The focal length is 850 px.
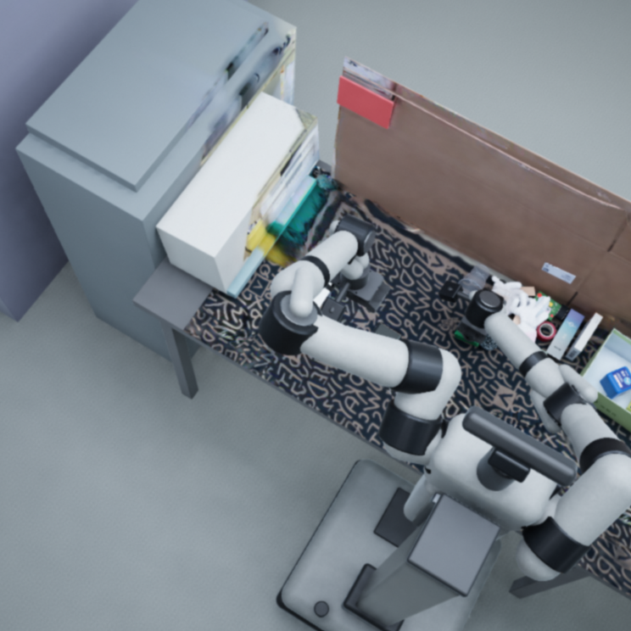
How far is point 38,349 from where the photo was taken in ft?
9.024

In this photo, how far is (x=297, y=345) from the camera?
1323 mm

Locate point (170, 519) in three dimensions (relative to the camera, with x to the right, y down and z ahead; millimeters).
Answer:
(-436, 615, 2558)

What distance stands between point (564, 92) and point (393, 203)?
1.498 meters

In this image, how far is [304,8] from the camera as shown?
3.367m

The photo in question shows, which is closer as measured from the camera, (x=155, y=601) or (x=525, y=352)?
(x=525, y=352)

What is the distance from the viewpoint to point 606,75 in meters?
3.310

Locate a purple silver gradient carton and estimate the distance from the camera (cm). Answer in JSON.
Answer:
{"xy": [572, 325], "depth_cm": 204.0}

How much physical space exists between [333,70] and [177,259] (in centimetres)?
152.1

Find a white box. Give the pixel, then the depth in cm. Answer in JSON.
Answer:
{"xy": [203, 215], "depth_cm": 193.9}

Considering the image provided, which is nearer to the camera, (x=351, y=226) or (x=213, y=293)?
(x=351, y=226)

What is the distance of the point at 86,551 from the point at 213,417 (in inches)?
21.50

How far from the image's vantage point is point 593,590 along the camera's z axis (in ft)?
8.318

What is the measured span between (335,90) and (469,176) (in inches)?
58.59

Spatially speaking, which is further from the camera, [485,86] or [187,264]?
[485,86]

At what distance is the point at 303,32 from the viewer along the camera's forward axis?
331.9 centimetres

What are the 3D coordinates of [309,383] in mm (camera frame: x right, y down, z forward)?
(-13, 159, 1972)

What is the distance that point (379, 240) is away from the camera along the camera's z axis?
2128 millimetres

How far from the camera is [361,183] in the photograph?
2118 millimetres
